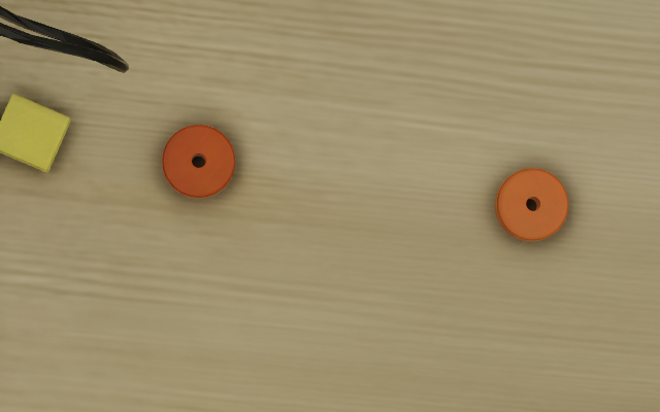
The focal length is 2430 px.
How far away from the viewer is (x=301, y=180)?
4.059ft

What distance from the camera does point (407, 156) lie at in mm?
1243

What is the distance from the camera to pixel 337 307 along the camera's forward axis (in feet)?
4.043

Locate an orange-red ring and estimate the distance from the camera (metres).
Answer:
(203, 177), 1.222 metres

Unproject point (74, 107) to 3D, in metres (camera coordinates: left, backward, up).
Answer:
(0.129, -1.231, 0.050)

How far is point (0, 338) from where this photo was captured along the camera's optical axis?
3.990ft

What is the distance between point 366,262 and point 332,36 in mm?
117

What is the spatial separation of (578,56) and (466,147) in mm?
76

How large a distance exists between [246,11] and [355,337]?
0.575ft

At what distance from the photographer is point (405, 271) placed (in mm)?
1237

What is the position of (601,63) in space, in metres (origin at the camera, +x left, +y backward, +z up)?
(-0.140, -1.257, 0.074)

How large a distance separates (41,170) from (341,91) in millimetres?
158

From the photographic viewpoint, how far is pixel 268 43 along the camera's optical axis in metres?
1.243

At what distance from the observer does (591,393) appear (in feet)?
4.065

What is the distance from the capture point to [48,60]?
123.2 centimetres
